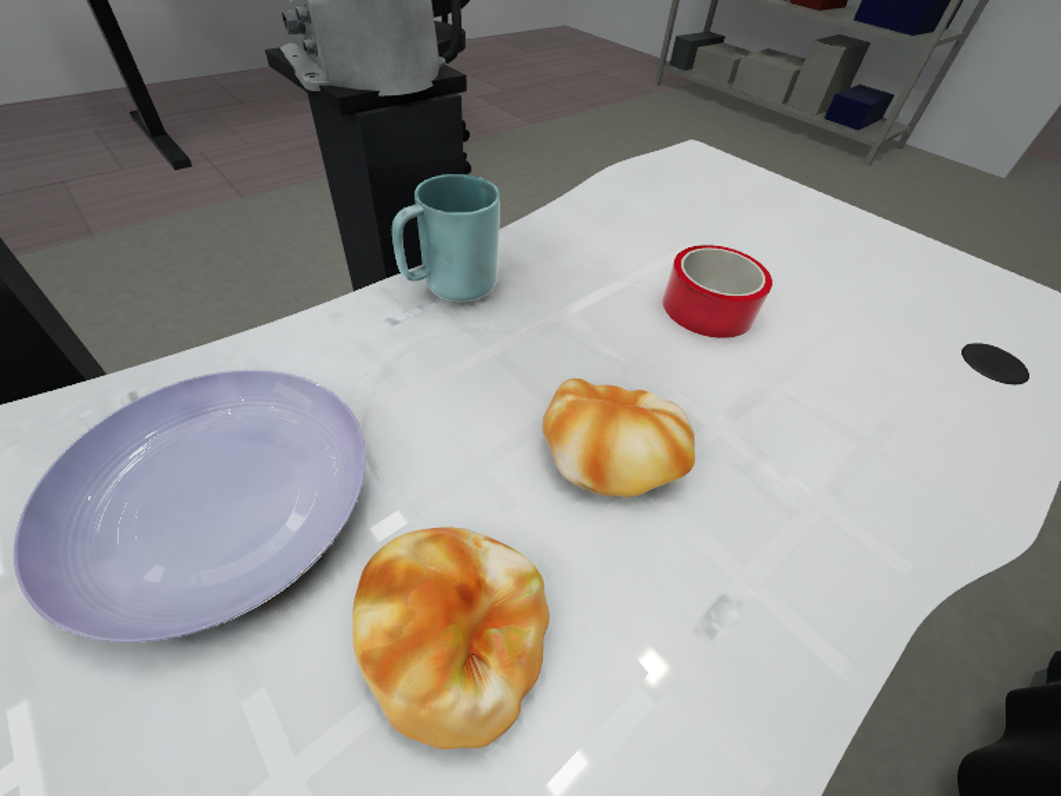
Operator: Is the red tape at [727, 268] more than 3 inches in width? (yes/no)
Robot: Yes
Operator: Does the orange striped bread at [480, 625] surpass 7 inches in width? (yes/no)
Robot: No
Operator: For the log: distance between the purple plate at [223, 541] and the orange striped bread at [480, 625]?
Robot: About 7.0 inches apart.
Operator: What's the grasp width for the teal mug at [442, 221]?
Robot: Somewhere near 3.8 inches.
